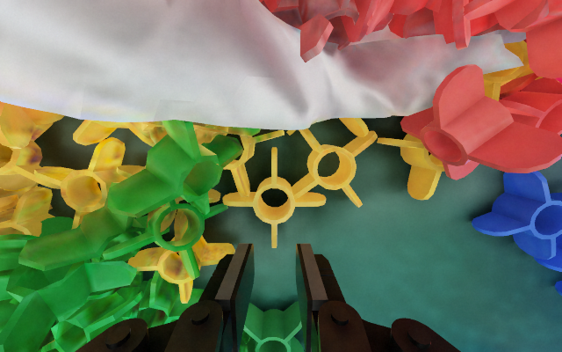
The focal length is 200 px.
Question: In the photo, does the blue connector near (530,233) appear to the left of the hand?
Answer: no

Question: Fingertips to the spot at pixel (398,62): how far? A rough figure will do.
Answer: 11 centimetres

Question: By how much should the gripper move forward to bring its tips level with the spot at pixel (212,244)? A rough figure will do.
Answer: 3 centimetres

